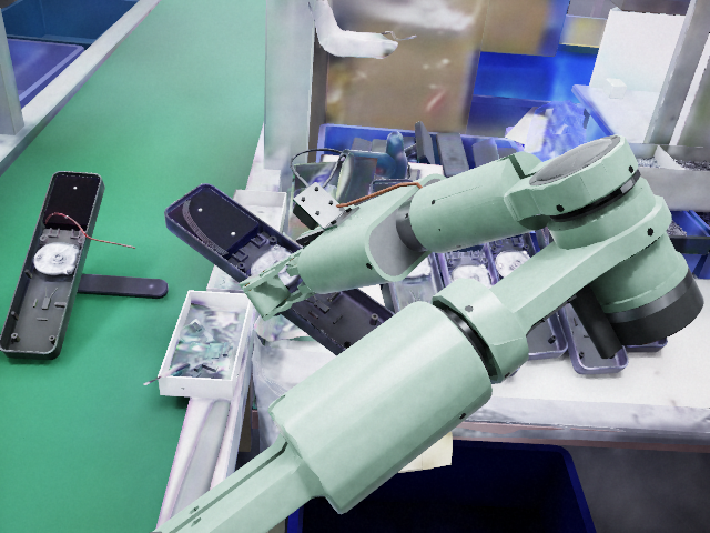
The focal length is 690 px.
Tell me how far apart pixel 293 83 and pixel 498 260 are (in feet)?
1.369

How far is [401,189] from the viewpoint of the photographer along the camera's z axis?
511mm

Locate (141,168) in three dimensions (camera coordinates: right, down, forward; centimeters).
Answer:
(-34.7, -16.0, 112.6)

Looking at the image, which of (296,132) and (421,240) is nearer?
(421,240)

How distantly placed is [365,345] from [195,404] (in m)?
0.407

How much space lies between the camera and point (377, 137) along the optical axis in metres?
2.038

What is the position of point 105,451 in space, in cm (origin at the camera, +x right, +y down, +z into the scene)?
(-23.7, 17.6, 66.0)

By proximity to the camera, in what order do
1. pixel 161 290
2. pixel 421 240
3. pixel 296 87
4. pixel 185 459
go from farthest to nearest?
pixel 296 87
pixel 161 290
pixel 185 459
pixel 421 240

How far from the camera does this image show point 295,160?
1108 mm

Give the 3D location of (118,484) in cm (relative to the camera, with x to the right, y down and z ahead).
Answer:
(-21.6, 19.9, 63.1)

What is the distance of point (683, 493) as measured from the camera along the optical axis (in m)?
1.521

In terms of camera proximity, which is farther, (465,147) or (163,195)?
(465,147)

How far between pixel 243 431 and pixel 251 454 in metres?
0.068

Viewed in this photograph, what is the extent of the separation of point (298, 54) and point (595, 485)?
1.117 metres

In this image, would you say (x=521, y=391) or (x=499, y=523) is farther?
(x=499, y=523)

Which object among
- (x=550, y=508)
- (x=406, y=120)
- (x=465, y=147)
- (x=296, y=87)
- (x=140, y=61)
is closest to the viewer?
(x=296, y=87)

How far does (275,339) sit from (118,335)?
183 millimetres

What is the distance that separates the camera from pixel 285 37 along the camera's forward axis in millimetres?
997

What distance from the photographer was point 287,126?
107.5 cm

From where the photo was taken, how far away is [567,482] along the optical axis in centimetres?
132.0

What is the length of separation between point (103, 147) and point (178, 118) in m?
0.171

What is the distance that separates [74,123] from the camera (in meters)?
1.241

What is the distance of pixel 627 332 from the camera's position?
0.373 metres
